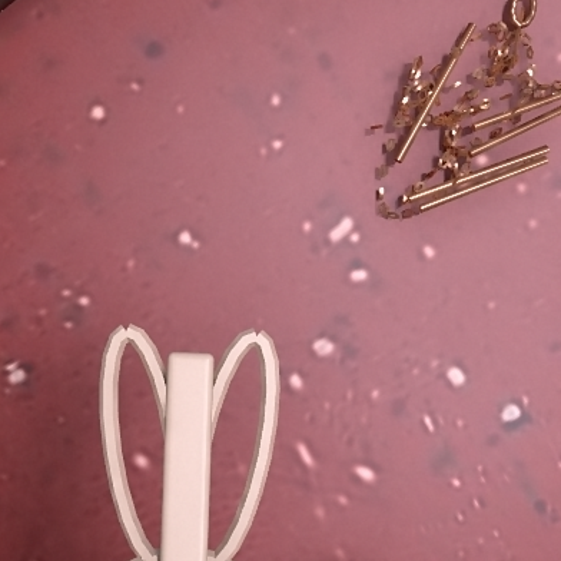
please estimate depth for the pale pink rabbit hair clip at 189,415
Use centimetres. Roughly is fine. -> 11 centimeters
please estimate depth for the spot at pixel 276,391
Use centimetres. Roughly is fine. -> 11 centimeters
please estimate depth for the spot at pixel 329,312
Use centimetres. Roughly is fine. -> 19 centimeters
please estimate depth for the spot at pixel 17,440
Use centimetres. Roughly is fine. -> 19 centimeters
